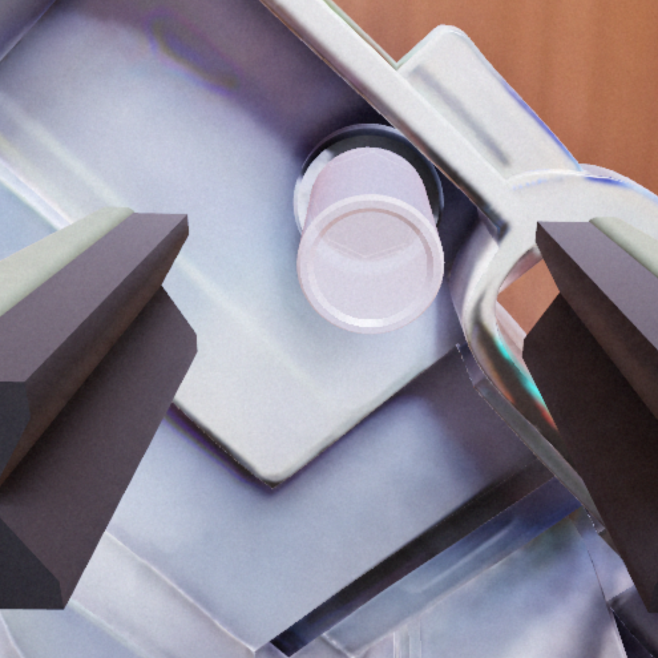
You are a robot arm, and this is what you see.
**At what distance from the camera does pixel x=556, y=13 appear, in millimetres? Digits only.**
202

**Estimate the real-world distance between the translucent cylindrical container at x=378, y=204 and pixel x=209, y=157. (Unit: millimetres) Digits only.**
74

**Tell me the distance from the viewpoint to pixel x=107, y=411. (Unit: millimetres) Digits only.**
75

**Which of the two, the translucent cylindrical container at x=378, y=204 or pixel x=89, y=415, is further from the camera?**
translucent cylindrical container at x=378, y=204

